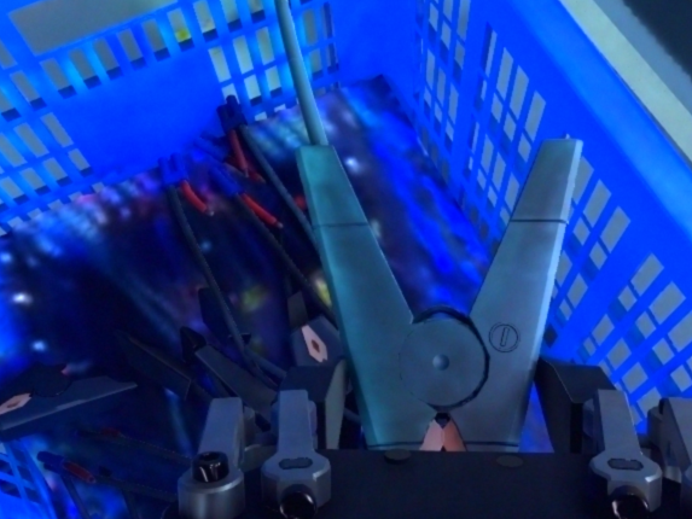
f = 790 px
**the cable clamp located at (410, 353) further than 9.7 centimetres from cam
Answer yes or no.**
Yes.

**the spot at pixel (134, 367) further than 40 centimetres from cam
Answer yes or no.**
Yes.

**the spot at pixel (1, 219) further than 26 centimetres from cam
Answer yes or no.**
Yes.

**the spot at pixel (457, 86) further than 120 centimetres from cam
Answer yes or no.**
No.

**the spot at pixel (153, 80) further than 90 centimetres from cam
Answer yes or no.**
No.

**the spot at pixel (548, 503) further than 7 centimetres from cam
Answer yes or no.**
Yes.

